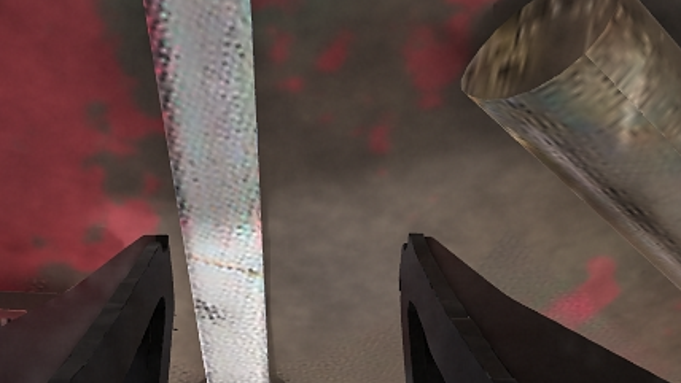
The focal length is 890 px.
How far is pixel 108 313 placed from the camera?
114 millimetres

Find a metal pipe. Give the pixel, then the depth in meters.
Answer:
(653, 126), 0.202 meters

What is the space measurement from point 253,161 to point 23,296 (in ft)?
0.291

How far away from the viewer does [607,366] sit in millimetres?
102

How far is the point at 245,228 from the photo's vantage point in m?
0.249

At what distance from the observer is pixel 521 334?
0.363ft

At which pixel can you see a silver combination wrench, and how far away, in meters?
[226,231], 0.249 meters

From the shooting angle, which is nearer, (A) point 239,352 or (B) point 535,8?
(B) point 535,8

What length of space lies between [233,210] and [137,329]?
11.9cm

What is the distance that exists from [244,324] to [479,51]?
0.117 m

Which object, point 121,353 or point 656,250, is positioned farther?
point 656,250

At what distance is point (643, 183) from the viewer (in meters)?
0.214

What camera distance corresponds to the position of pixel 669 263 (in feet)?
0.800

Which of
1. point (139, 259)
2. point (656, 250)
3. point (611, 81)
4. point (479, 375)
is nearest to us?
point (479, 375)

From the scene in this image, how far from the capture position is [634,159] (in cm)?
20.8

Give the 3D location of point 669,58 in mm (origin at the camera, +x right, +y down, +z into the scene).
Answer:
(72, -29, 200)

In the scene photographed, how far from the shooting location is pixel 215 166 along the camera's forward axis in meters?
0.233

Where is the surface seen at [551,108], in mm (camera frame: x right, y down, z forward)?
(46, -18, 198)
